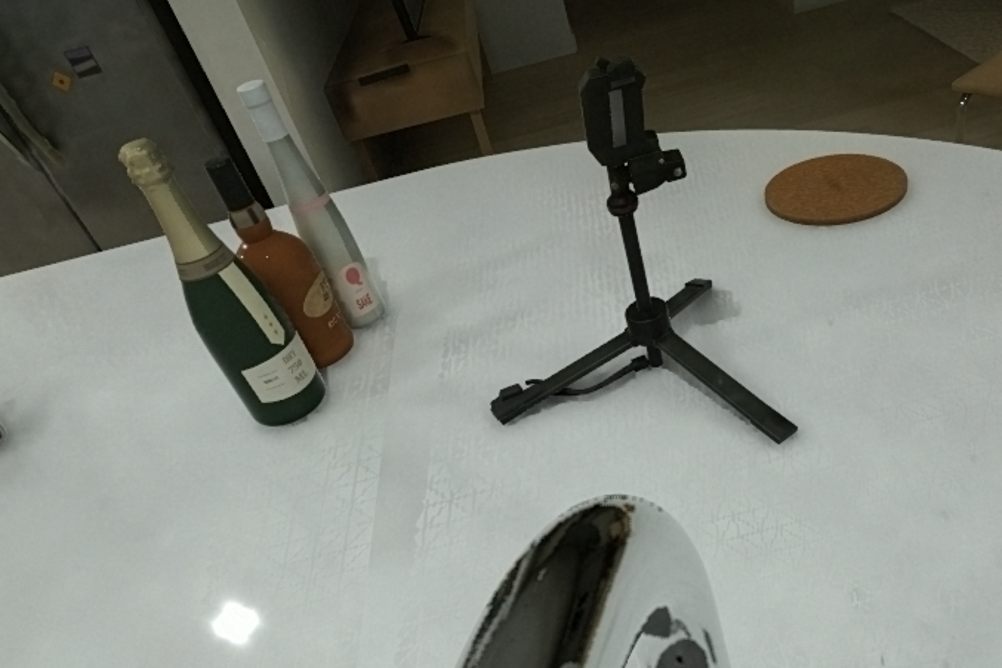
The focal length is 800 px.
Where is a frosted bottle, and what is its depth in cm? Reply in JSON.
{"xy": [357, 298], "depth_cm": 100.7}
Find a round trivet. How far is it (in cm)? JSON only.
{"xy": [839, 202], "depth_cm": 101.6}
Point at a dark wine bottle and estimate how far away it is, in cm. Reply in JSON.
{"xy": [231, 304], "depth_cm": 81.6}
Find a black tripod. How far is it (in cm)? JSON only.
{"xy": [604, 134], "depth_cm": 67.9}
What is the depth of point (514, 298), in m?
1.02
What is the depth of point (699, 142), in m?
1.27
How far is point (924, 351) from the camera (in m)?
0.79
